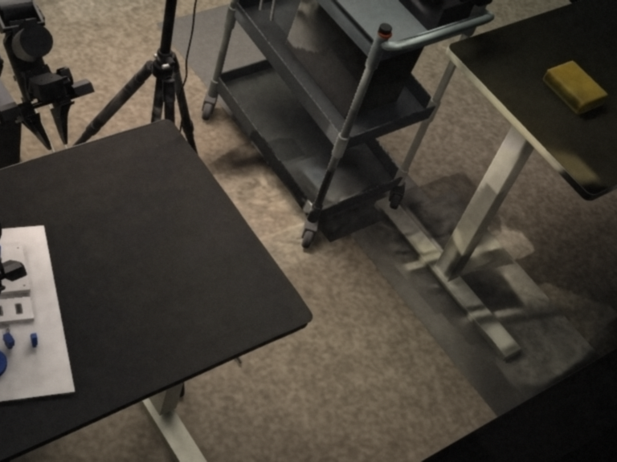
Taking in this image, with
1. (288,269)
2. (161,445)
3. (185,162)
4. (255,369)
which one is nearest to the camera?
(185,162)

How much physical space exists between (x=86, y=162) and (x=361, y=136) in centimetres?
98.9

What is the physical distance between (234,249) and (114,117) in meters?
1.353

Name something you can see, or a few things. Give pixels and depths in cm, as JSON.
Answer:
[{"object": "yellow box", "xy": [561, 82], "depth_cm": 280.4}, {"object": "light stand", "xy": [168, 85], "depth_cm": 236.4}, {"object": "cart", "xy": [360, 171], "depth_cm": 344.0}]

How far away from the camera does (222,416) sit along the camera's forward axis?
112.41 inches

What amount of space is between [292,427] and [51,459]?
25.10 inches

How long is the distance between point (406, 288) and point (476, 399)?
0.404 metres

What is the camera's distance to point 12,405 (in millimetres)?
1889

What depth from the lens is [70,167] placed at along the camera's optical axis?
2.258 metres

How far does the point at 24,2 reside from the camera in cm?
188.8

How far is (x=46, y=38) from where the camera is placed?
1.833m

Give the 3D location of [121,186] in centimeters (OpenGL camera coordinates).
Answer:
(-39.3, 9.4, -226.0)

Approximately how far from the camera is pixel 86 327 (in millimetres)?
2025

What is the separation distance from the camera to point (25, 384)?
1.913m

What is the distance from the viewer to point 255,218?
10.857 ft

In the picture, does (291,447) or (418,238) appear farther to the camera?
(418,238)

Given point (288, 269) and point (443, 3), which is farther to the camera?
point (288, 269)

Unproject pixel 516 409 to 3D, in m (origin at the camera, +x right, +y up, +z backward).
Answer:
(0.588, -0.505, -3.075)
